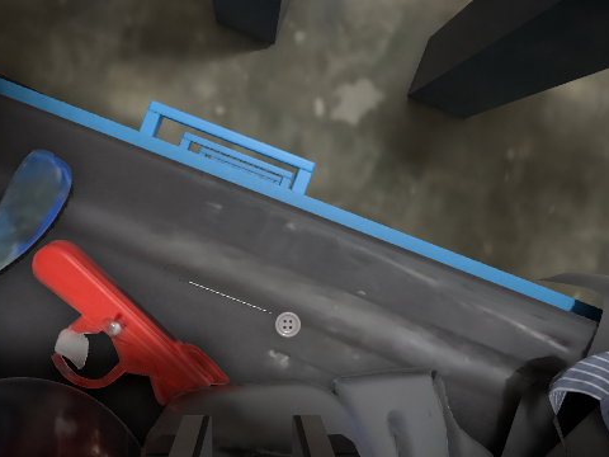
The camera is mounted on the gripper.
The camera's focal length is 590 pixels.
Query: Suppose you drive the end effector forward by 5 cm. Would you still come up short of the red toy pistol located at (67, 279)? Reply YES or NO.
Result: YES.
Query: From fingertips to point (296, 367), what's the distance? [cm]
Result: 12.3 cm.
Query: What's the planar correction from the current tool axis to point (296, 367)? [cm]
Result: Right 1.9 cm; down 1.3 cm.
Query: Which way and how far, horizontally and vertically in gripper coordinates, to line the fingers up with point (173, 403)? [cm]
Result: Left 3.3 cm; down 2.2 cm.
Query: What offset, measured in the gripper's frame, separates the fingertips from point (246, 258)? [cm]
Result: Left 0.3 cm; up 3.6 cm; forward 12.4 cm.
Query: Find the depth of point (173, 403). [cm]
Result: 24.7 cm.
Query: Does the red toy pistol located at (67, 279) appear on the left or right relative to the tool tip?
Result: Left.
